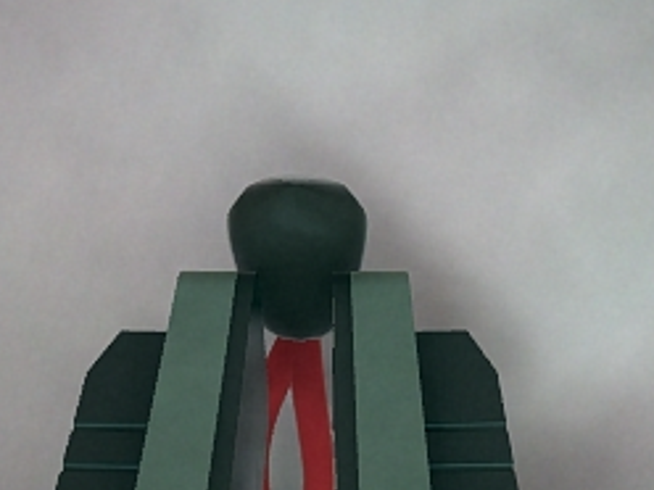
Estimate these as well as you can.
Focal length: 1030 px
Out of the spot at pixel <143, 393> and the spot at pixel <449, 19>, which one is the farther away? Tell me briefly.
Probably the spot at pixel <449, 19>.

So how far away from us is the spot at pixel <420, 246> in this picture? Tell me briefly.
It's about 143 millimeters away.

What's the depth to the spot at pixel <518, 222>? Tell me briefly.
143 millimeters or so.

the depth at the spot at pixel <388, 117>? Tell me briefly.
I'd say 140 millimeters.

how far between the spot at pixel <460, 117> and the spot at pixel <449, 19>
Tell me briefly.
I'd say 13 millimeters.

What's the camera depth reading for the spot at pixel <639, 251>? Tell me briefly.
Maybe 144 millimeters.

